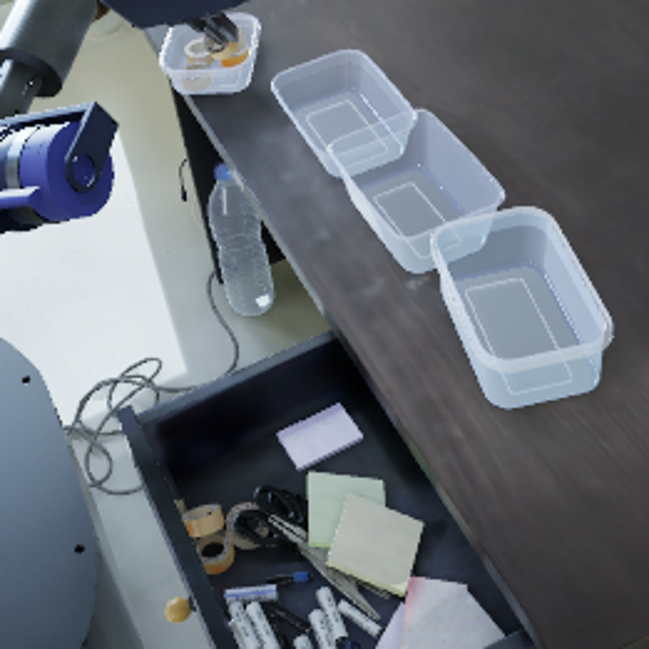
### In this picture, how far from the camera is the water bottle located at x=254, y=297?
about 2.07 m

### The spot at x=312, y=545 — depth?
about 1.15 m

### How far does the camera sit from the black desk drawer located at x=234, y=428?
about 1.23 m

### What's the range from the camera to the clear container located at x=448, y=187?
about 1.24 m

